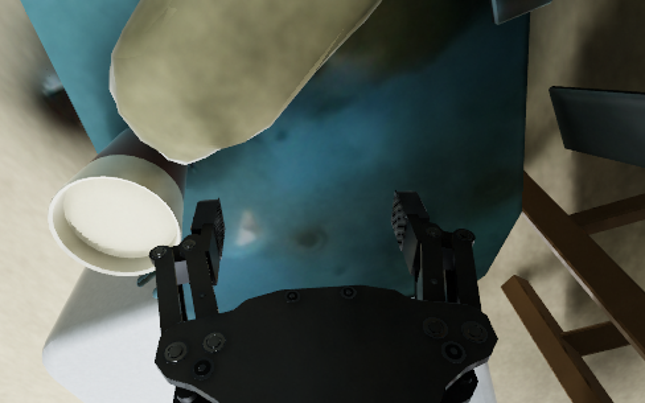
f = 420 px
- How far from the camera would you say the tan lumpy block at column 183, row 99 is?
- Depth: 16.5 cm.
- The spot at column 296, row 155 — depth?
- Estimated at 27.1 cm.
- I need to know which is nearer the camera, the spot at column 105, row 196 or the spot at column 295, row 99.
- Going with the spot at column 105, row 196.
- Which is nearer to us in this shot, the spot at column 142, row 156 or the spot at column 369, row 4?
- The spot at column 369, row 4 sits closer.
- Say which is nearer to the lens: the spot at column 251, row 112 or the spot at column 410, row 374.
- That's the spot at column 410, row 374.
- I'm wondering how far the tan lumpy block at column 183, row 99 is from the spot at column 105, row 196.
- About 7.2 cm, straight-line.
